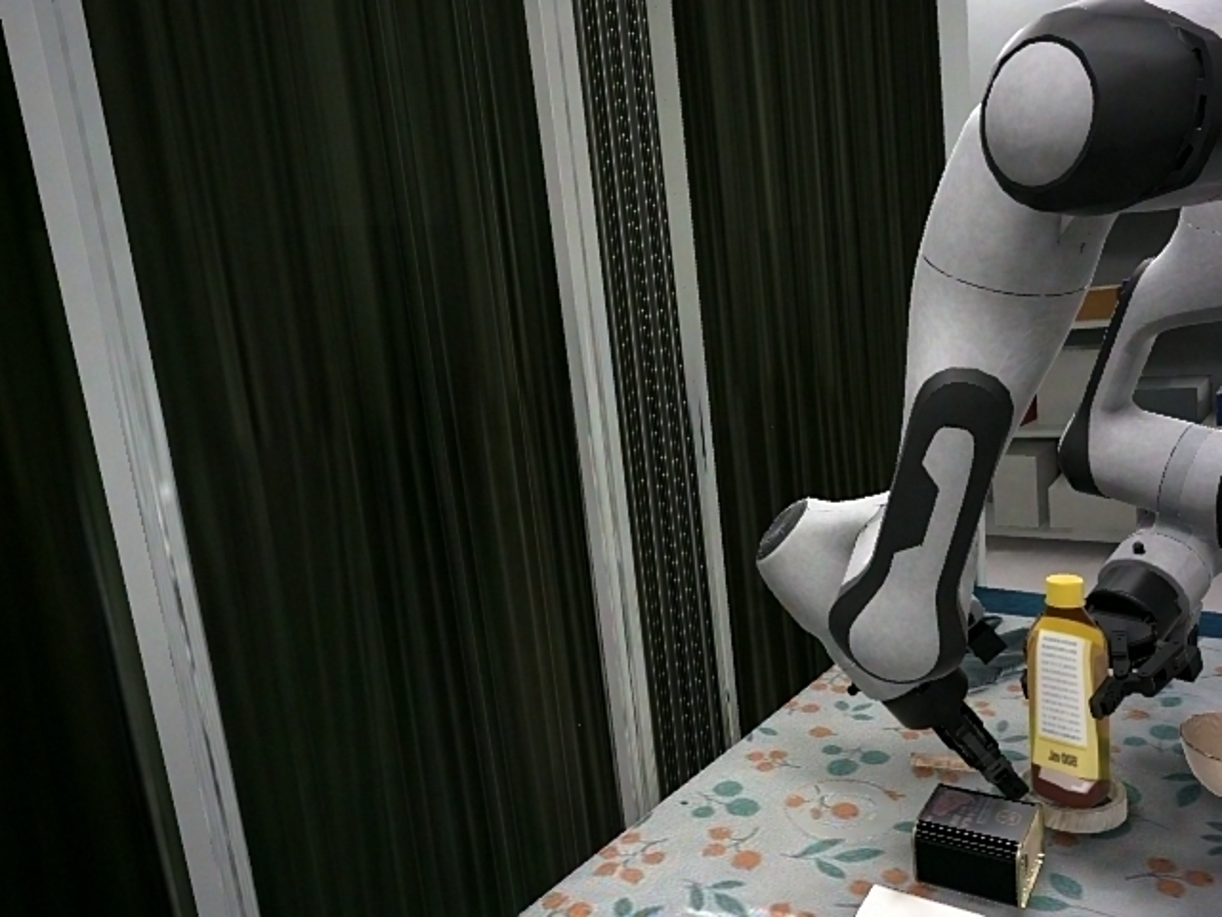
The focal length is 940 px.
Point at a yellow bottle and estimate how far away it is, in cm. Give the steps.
Position in the image: (1062, 730)
Edges: (1066, 607), (1071, 808)
Span in pixels = √((1071 − 1066)² + (808 − 607)²) = 201 px
True span ≈ 18.3 cm
Depth = focal length × true span ÷ span in pixels = 940 × 18.3 ÷ 201 = 85.6 cm
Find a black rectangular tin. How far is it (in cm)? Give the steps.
Position in the image: (993, 847)
Edges: (965, 893), (991, 794)
Span in pixels = √((991 − 965)² + (893 − 794)²) = 102 px
True span ≈ 8.8 cm
Depth = focal length × true span ÷ span in pixels = 940 × 8.8 ÷ 102 = 81.1 cm
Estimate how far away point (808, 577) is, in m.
0.79
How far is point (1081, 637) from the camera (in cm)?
82.7
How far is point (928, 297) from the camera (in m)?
0.62
